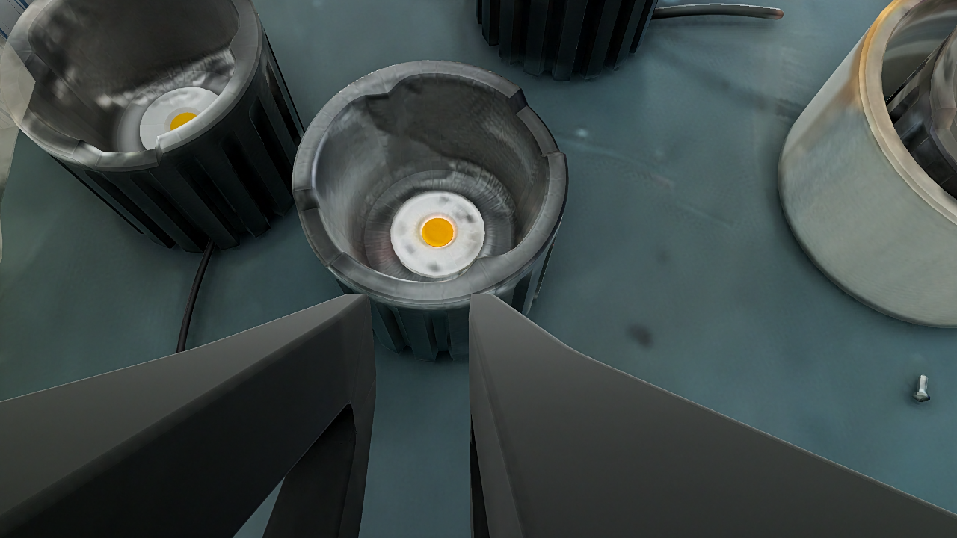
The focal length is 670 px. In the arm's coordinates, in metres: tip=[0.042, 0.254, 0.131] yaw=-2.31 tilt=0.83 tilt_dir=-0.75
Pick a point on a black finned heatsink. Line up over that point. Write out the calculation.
Black finned heatsink: at (383, 223)
Going straight down, the gripper lands at: (449, 441)
Offset right in the picture ~ -0.018 m
Offset up in the picture ~ 0.055 m
Picture right, in the arm's axes = (cos(yaw), sin(yaw)) = (cos(-2.31), sin(-2.31)) = (-0.674, -0.739)
Picture up, in the arm's axes = (-sin(yaw), cos(yaw)) = (0.739, -0.674)
Move = offset right * picture right + offset up * picture up = -0.018 * (-0.674, -0.739) + 0.055 * (0.739, -0.674) = (0.053, -0.024) m
Goal = tip + move = (0.042, 0.254) + (0.053, -0.024) = (0.095, 0.230) m
Distance to move = sqrt(0.053**2 + (-0.024)**2) = 0.058 m
Lined up before moving (within 0.02 m)? 0.058 >= 0.02, so no
